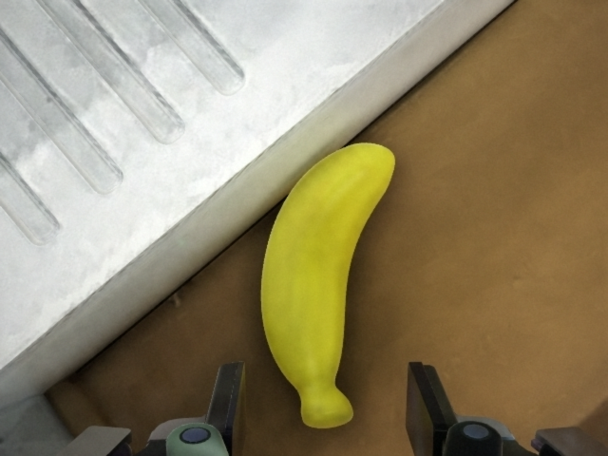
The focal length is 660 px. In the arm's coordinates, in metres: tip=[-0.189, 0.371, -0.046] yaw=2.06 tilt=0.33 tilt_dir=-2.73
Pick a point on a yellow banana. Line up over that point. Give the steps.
Yellow banana: at (347, 198)
Going straight down, the gripper lands at: (322, 388)
Error right in the image ≈ 0.008 m
Error up in the image ≈ 0.062 m
Image right, in the arm's axes = (cos(yaw), sin(yaw)) = (cos(2.06), sin(2.06)) = (-0.470, 0.883)
Image up, in the arm's axes = (-sin(yaw), cos(yaw)) = (-0.883, -0.470)
Move = error right * image right + error up * image up = 0.008 * (-0.470, 0.883) + 0.062 * (-0.883, -0.470) = (-0.059, -0.022) m
Target = tip + move = (-0.189, 0.371) + (-0.059, -0.022) = (-0.248, 0.349) m
Length of the move = sqrt((-0.059)^2 + (-0.022)^2) = 0.063 m
Lined up before moving (within 0.02 m)? 0.063 >= 0.02, so no
